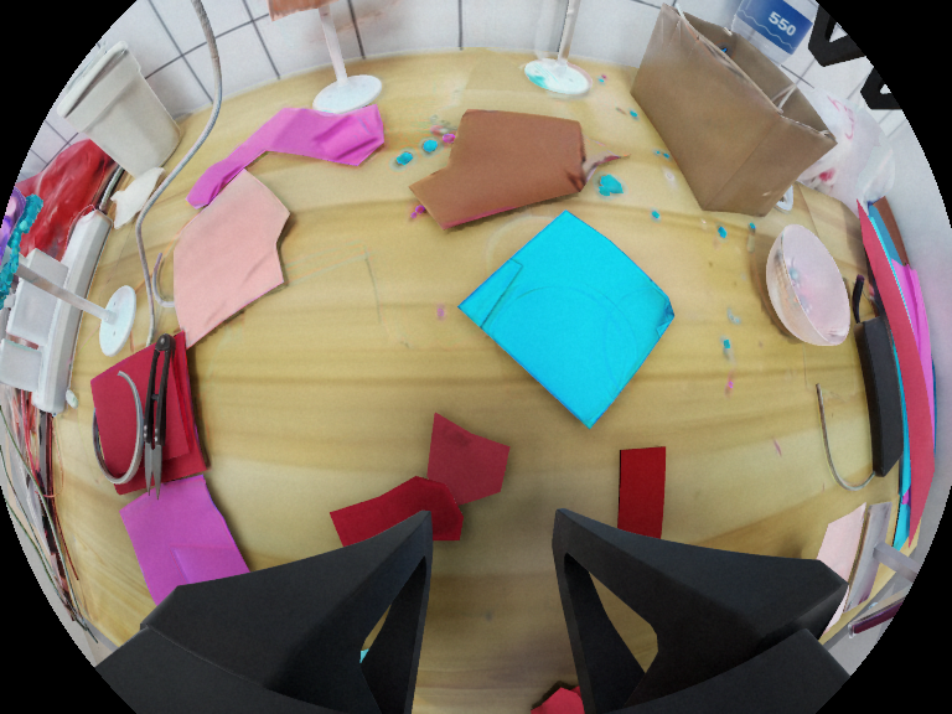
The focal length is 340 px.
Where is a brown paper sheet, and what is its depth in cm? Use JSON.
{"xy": [507, 166], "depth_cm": 19.2}
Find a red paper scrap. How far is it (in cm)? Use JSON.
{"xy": [455, 446], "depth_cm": 15.8}
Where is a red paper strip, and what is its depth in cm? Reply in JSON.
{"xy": [647, 517], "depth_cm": 15.0}
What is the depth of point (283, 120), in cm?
20.6
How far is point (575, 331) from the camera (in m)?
0.170
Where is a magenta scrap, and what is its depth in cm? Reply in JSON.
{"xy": [329, 138], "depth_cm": 19.9}
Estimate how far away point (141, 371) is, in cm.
15.2
